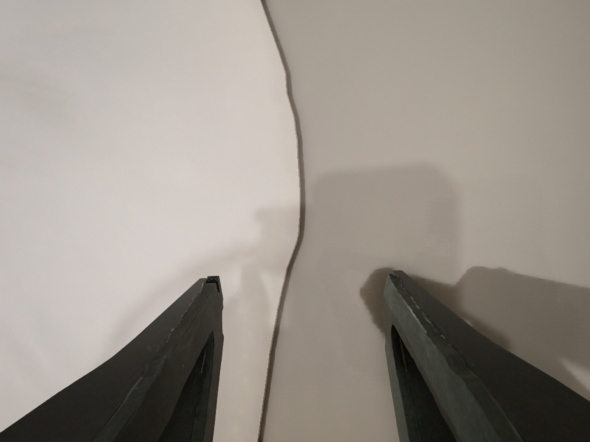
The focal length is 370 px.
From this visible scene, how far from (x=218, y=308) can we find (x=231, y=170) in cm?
6.1

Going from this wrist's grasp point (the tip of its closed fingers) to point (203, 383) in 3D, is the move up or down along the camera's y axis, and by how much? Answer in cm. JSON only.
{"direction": "down", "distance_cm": 1.9}

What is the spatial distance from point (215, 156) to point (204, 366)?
0.264 feet

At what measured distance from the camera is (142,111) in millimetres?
160

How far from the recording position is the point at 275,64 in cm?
13.5

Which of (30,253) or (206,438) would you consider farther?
(30,253)

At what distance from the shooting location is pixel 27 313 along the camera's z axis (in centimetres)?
19.5

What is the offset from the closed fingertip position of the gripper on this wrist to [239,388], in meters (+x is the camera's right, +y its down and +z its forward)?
(-0.023, 0.045, 0.043)

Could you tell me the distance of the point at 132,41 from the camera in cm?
16.0

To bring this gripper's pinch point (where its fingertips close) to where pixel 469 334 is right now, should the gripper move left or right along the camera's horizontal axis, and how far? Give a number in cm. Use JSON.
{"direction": "right", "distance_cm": 2.8}

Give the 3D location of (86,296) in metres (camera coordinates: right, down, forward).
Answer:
(-0.098, 0.035, 0.175)

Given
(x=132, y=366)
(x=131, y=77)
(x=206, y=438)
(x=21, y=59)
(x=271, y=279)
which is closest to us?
(x=132, y=366)

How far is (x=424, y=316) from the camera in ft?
0.232

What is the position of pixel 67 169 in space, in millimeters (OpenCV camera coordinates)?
(-109, -25, 180)

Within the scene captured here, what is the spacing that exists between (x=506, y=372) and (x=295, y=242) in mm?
87

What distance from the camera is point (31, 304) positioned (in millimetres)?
194

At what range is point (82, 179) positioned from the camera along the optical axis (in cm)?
17.6

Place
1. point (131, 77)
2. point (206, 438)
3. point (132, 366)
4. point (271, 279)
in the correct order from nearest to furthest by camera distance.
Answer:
point (132, 366) → point (206, 438) → point (271, 279) → point (131, 77)

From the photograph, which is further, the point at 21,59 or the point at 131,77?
the point at 21,59

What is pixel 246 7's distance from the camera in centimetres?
13.9

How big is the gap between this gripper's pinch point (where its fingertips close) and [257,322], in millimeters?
46

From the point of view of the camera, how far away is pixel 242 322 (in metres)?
0.142

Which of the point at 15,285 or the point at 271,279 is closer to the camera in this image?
the point at 271,279

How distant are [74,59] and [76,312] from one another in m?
0.119

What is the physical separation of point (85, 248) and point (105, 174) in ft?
0.121

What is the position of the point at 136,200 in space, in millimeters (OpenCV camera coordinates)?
(-68, -9, 161)

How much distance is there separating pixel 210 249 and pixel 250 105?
0.185ft
